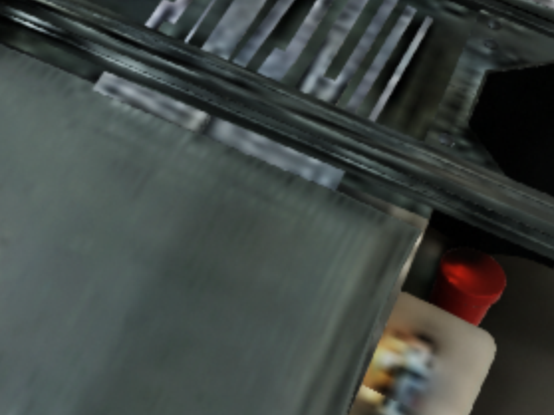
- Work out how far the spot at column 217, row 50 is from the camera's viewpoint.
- approximately 86.1 cm
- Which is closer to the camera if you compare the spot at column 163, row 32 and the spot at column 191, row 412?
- the spot at column 191, row 412
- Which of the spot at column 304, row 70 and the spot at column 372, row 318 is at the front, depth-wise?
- the spot at column 372, row 318
